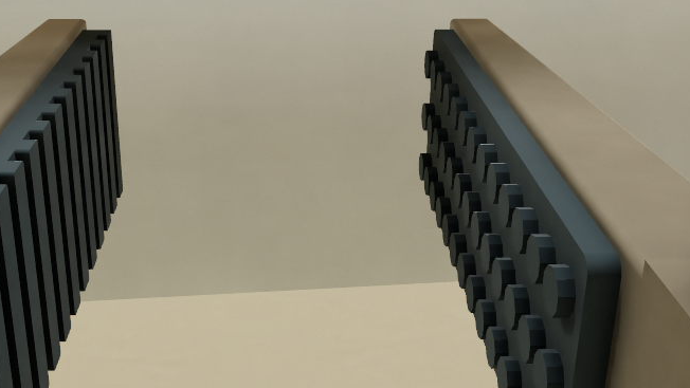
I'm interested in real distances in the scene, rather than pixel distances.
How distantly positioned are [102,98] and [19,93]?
0.064 ft

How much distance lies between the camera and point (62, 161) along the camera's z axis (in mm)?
76

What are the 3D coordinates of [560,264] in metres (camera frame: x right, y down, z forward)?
(0.013, 0.004, 0.056)

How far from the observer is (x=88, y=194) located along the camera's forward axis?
0.09m

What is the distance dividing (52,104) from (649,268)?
0.05 metres

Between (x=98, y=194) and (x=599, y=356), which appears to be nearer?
(x=599, y=356)

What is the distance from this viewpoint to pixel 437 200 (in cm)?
9.5

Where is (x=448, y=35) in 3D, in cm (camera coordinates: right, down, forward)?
(1.1, -1.7, 9.8)

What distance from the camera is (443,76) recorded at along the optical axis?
92 millimetres

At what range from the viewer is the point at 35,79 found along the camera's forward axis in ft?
0.26

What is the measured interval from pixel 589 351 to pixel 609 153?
16 millimetres

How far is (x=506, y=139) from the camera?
0.231 ft

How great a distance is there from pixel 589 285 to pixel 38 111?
0.04m

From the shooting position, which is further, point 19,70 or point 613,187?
point 19,70

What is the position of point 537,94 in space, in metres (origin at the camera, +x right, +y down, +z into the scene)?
(0.016, -0.008, 0.077)

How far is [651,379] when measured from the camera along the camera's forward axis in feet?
0.16

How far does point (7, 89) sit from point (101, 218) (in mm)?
21

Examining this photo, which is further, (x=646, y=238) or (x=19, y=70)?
(x=19, y=70)

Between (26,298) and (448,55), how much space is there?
0.159 feet

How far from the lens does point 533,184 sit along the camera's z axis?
6.3cm

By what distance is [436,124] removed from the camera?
0.321 ft
